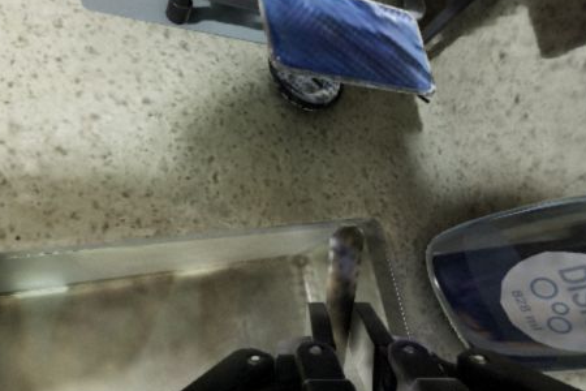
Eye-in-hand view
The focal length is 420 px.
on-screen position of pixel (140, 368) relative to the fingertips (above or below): Below.
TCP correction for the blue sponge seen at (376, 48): 6 cm right and 14 cm up.
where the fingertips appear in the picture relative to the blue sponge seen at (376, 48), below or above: Below.
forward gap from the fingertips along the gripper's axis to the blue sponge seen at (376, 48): 18 cm.
